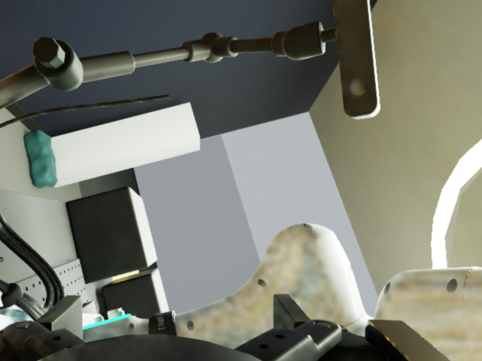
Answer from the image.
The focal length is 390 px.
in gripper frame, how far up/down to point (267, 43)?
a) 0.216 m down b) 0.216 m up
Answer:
b) 0.216 m up
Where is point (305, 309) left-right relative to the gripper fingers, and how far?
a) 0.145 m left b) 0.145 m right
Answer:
b) 0.145 m right
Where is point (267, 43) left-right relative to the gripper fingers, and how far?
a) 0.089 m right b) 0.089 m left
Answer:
a) 0.089 m right
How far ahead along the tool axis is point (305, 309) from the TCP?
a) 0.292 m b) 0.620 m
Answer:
a) 0.292 m
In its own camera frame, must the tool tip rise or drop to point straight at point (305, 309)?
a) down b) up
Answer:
a) down
